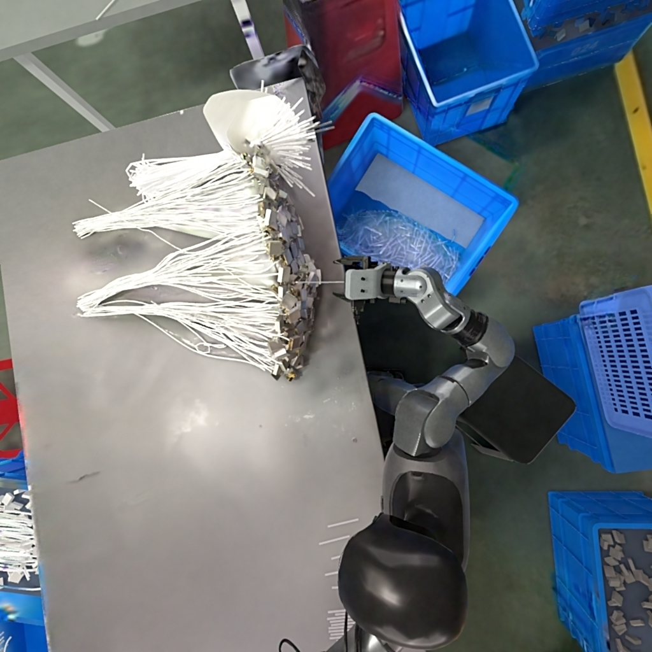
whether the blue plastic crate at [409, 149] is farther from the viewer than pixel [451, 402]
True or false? true
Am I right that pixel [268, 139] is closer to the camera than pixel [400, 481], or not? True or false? false
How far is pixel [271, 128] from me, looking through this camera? 0.784 m
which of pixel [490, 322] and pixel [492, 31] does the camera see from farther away pixel [492, 31]
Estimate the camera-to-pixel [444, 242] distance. 1.301 m
